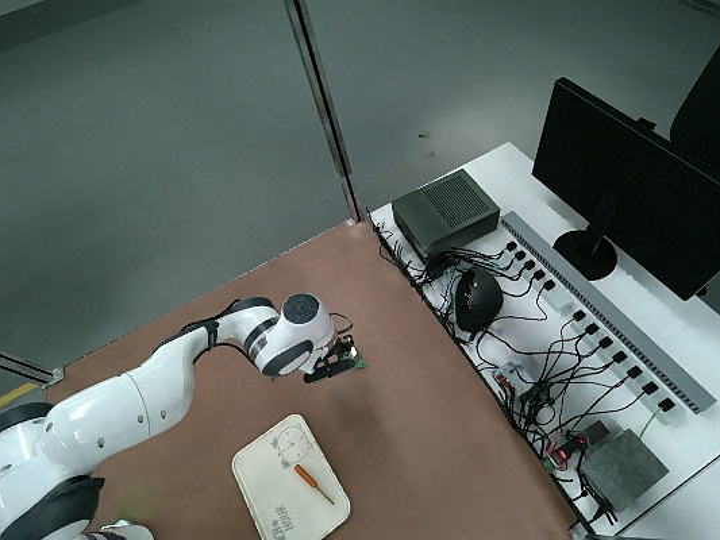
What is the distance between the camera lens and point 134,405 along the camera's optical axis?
1.981 ft

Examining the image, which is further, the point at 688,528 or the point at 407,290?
the point at 407,290

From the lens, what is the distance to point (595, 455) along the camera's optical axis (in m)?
0.921

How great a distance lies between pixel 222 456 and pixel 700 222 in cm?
135.1

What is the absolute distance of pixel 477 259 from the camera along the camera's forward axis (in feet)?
4.410

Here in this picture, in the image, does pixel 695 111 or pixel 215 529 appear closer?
pixel 215 529

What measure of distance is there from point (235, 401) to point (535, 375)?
87.9 cm

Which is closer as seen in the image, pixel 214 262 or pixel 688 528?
pixel 688 528

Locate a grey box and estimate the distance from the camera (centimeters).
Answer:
(634, 473), 88.7 centimeters

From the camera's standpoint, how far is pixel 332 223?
8.249 ft

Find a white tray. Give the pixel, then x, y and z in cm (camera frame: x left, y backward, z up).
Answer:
(266, 470), at (24.8, -109.2, -54.0)

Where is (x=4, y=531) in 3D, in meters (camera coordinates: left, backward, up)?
(0.450, -0.539, -0.333)

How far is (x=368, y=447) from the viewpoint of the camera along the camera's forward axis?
107.9cm

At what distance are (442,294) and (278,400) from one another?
1.975ft

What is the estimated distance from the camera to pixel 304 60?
3.190 ft

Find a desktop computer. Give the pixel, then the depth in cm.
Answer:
(459, 205), 134.0 cm

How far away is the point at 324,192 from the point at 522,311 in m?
1.755

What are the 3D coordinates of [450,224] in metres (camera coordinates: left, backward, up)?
(-0.303, -1.305, 0.151)

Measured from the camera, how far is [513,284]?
1271mm

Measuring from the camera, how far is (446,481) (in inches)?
39.40
